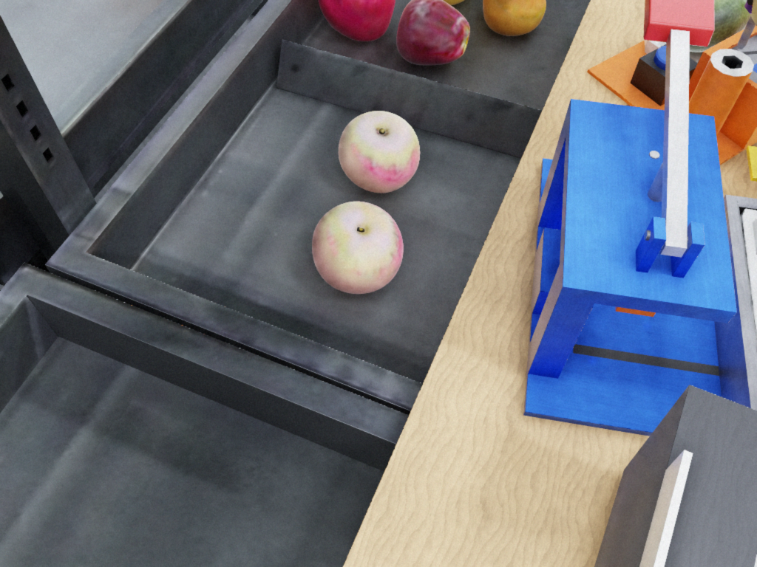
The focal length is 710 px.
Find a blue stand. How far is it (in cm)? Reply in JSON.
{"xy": [625, 303], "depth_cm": 42.3}
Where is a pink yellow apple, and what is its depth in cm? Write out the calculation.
Pixel: (368, 252)
Edges: (311, 247), (403, 247)
Span in pixels = 403 - 311 = 92 px
Physical span ≈ 8.2 cm
Distance = focal length * physical span / span in pixels = 710 * 8.2 / 92 = 63.3 cm
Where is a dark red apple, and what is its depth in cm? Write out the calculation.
Pixel: (446, 43)
Edges: (397, 32), (469, 32)
Span in pixels = 469 - 397 = 72 px
Physical span ≈ 8.2 cm
Distance = focal length * physical span / span in pixels = 710 * 8.2 / 72 = 80.9 cm
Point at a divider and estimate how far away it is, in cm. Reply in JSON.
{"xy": [479, 129], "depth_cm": 76.7}
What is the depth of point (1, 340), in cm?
57.6
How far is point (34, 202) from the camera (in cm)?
60.0
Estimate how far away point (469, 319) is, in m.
0.55
